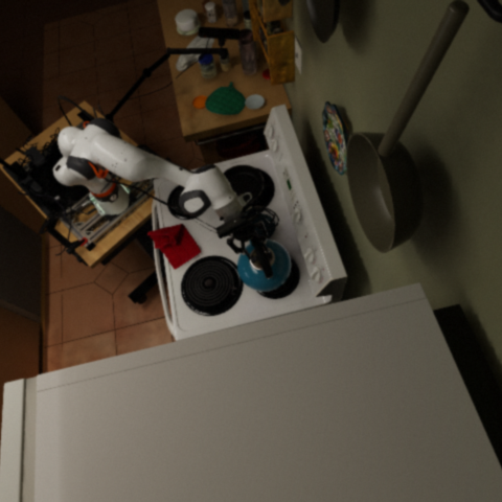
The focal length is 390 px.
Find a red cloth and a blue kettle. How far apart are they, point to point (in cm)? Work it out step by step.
Red cloth: at (175, 248), depth: about 162.0 cm
Blue kettle: at (263, 283), depth: about 141.5 cm
Offset across the image: about 37.7 cm
Depth offset = 162.0 - 141.5 = 20.5 cm
Straight-line distance = sqrt(offset across the image^2 + depth offset^2) = sqrt(37.7^2 + 20.5^2) = 42.9 cm
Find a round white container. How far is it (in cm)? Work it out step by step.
Position in the image: (192, 25)
Edge pixels: (185, 9), (190, 35)
Apparent span = sqrt((190 - 185)^2 + (35 - 9)^2) = 26 px
Real span: about 14.1 cm
Depth = focal length * real span / apparent span = 390 * 14.1 / 26 = 211.5 cm
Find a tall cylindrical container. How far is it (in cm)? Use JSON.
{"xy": [246, 52], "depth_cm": 187.4}
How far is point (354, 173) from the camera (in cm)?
81.9
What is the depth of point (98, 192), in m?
1.744
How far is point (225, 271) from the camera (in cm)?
157.2
